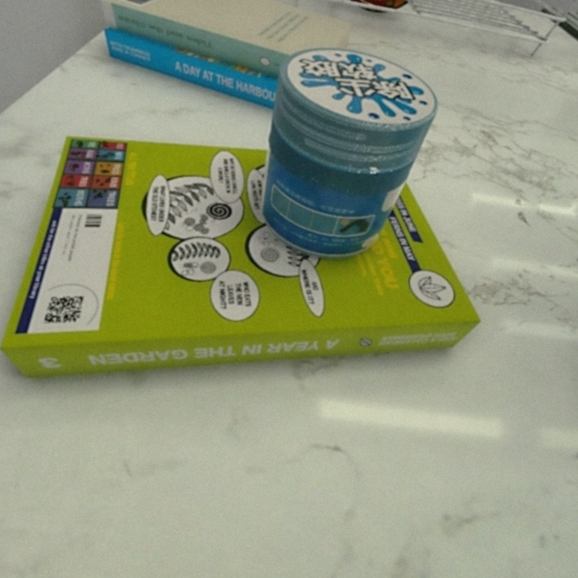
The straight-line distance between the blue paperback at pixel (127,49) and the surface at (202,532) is 15.3 in.
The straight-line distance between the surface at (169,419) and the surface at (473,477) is 5.0 in.
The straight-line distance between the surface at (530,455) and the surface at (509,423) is 0.6 in.
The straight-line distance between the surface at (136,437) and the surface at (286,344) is 2.7 in.
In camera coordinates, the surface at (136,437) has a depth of 5.5 in.
